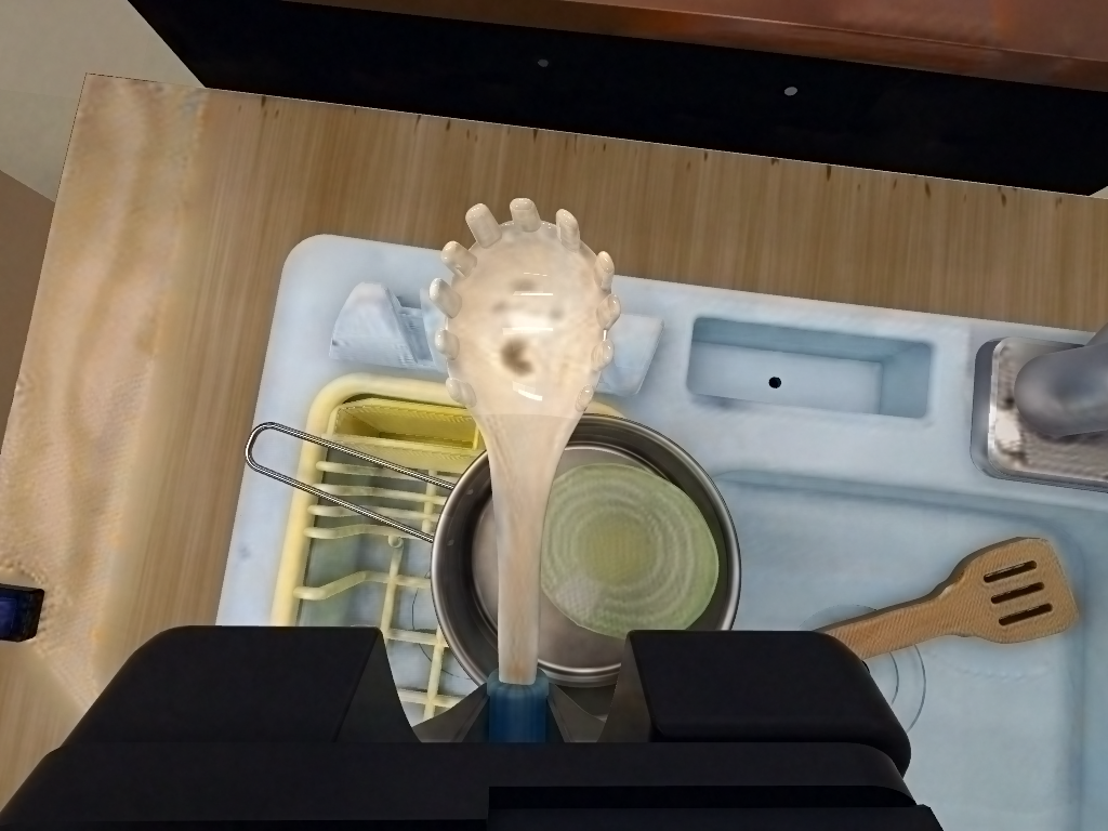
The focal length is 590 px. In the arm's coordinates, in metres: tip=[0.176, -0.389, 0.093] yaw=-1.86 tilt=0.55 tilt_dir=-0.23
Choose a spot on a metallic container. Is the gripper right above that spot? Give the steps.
Metallic container: at (465, 524)
Spot straight below the gripper: (527, 633)
Offset right in the image: about -0.023 m
Offset up in the image: about 0.039 m
Image right, in the arm's axes = (cos(yaw), sin(yaw)) = (cos(-1.86), sin(-1.86)) = (-0.285, -0.958)
Image up, in the arm's axes = (-sin(yaw), cos(yaw)) = (0.958, -0.285)
Move = offset right * image right + offset up * image up = -0.023 * (-0.285, -0.958) + 0.039 * (0.958, -0.285) = (0.044, 0.011) m
Goal = tip + move = (0.176, -0.389) + (0.044, 0.011) = (0.220, -0.378) m
Length of the move = sqrt(0.044^2 + 0.011^2) = 0.045 m
Lined up (within 0.02 m)? 0.045 >= 0.02, so no
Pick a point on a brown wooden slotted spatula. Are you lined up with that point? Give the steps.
Brown wooden slotted spatula: at (974, 612)
Spot straight below the gripper: (527, 633)
Offset right in the image: about 0.202 m
Offset up in the image: about -0.002 m
Image right, in the arm's axes = (cos(yaw), sin(yaw)) = (cos(-1.86), sin(-1.86)) = (-0.285, -0.958)
Image up, in the arm's axes = (-sin(yaw), cos(yaw)) = (0.958, -0.285)
Move = offset right * image right + offset up * image up = 0.202 * (-0.285, -0.958) + (-0.002) * (0.958, -0.285) = (-0.059, -0.193) m
Goal = tip + move = (0.176, -0.389) + (-0.059, -0.193) = (0.117, -0.582) m
Length of the move = sqrt((-0.059)^2 + (-0.193)^2) = 0.202 m
Lined up (within 0.02 m)? 0.202 >= 0.02, so no
